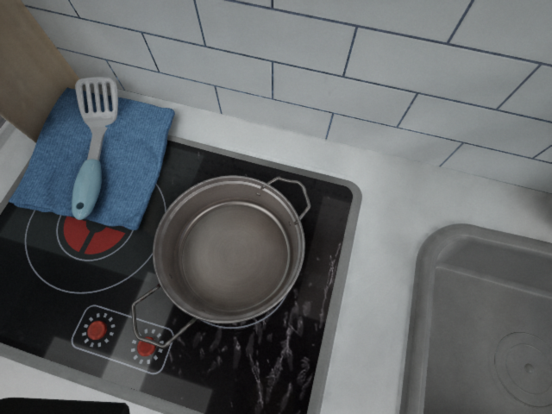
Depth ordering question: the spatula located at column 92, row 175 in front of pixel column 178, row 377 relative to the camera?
no

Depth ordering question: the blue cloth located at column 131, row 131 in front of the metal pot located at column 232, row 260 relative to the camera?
no

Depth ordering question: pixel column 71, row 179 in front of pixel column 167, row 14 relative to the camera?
no

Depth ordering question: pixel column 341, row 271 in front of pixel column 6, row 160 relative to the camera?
yes

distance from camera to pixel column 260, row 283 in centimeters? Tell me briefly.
Maybe 22.4 cm.

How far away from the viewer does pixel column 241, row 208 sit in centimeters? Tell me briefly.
Somewhere near 24.6 cm.

